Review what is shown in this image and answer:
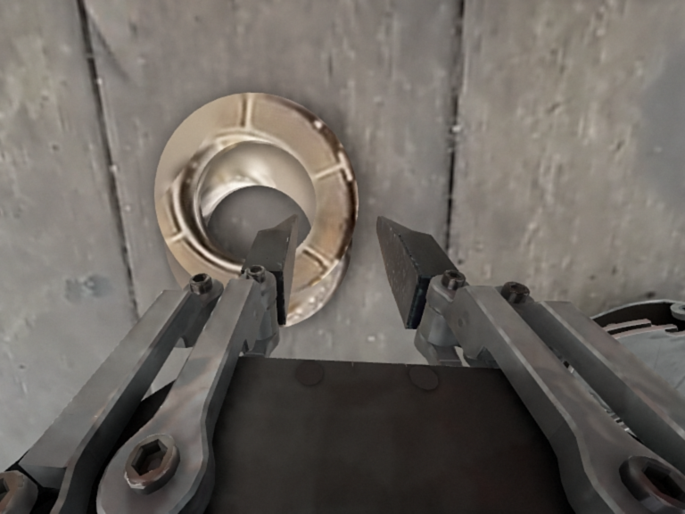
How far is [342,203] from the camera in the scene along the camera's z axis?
0.463 feet

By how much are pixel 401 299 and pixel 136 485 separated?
8.0 centimetres

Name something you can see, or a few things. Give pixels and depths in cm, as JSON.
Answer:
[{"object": "thick metal ring", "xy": [331, 217], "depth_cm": 14.2}]

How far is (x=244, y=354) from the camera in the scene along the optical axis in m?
0.070

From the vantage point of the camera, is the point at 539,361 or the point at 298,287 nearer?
the point at 539,361

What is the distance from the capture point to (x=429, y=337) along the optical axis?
79 millimetres

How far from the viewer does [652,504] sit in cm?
3.1

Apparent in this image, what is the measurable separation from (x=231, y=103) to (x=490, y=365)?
14.3cm

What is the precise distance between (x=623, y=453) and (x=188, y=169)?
6.20 inches

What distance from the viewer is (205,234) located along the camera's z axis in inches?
5.41

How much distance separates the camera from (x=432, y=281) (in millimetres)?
76

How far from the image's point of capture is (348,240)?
0.145 meters

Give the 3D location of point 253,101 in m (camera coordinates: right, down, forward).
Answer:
(-0.043, -0.073, 0.127)

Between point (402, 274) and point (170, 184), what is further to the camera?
point (170, 184)

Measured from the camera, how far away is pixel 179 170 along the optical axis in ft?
0.425

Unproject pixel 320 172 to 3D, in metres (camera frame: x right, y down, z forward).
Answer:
(-0.012, -0.041, 0.137)
